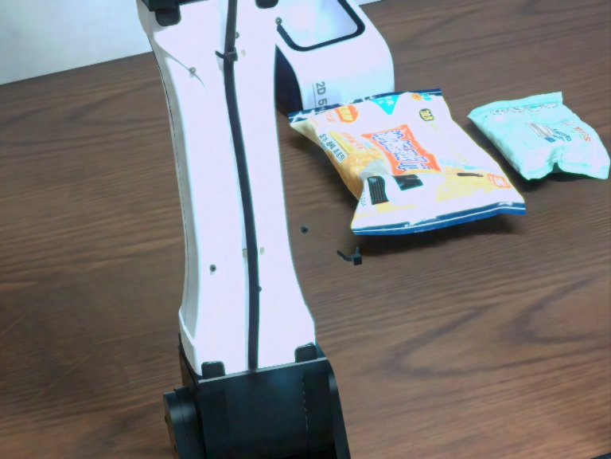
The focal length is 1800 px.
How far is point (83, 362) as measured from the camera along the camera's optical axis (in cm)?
124.1

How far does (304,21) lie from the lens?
5.144ft

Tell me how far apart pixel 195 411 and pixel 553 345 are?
0.36 meters

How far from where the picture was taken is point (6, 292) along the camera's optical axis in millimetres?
1328

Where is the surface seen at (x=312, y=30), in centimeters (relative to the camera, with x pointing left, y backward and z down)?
(-0.6, -157.2, -17.3)

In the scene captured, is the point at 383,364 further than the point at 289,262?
Yes

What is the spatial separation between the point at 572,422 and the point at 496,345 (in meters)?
0.10

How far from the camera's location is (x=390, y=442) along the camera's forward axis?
113.9 cm

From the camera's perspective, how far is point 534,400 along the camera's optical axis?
116.6 cm

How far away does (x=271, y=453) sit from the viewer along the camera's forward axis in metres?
0.94

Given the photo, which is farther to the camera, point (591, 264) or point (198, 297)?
point (591, 264)

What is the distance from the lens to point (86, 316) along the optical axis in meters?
1.29

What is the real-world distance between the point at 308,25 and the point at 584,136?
287mm

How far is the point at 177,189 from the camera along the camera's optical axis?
1445 millimetres

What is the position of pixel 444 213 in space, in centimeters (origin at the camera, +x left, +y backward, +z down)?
(-10.1, -131.9, -1.1)

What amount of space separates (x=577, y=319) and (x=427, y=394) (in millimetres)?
133

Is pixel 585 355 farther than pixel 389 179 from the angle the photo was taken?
No

